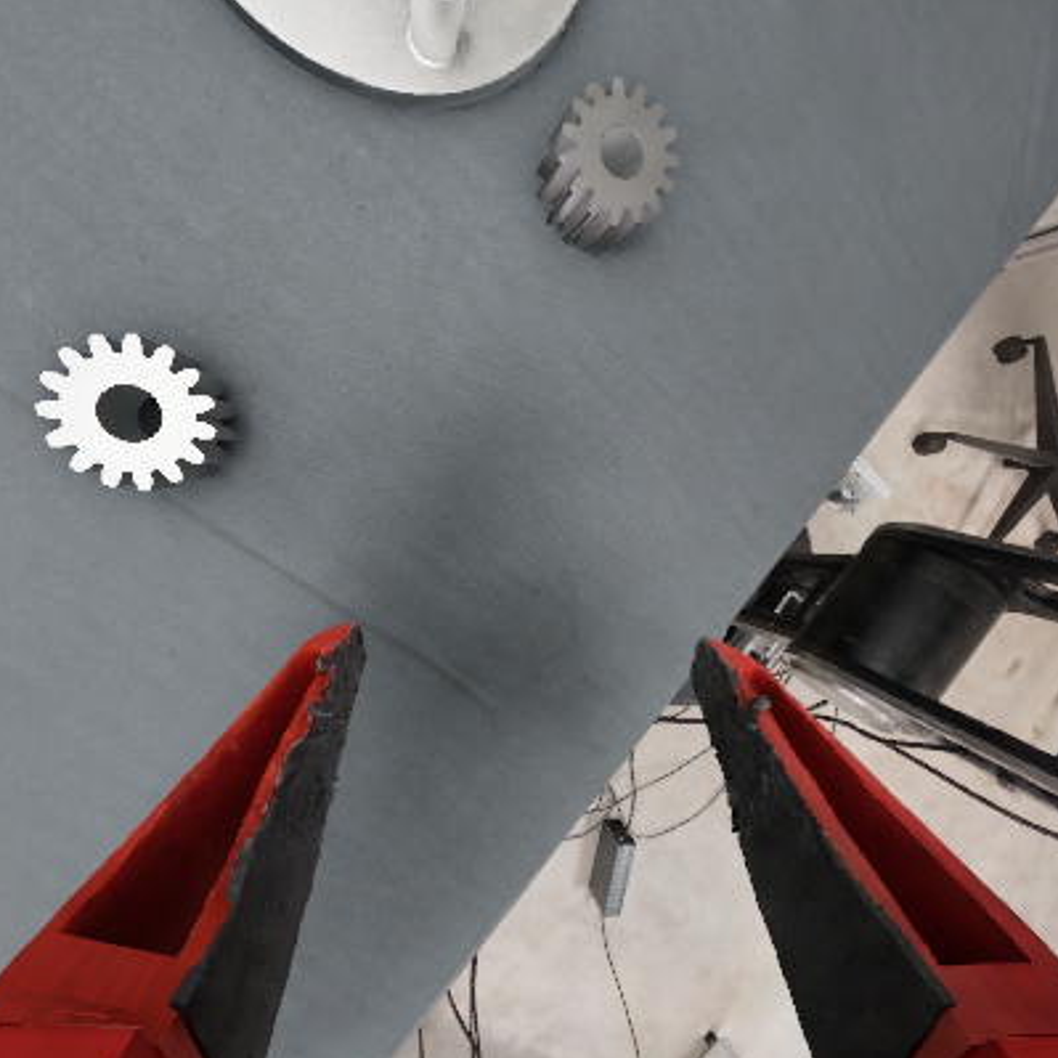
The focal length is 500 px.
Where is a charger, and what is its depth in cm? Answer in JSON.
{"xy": [621, 849], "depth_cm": 125.9}
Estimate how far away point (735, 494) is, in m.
0.226
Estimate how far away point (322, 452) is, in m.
0.176
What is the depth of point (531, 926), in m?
1.338
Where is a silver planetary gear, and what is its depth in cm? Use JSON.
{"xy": [600, 181], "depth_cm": 16.2}
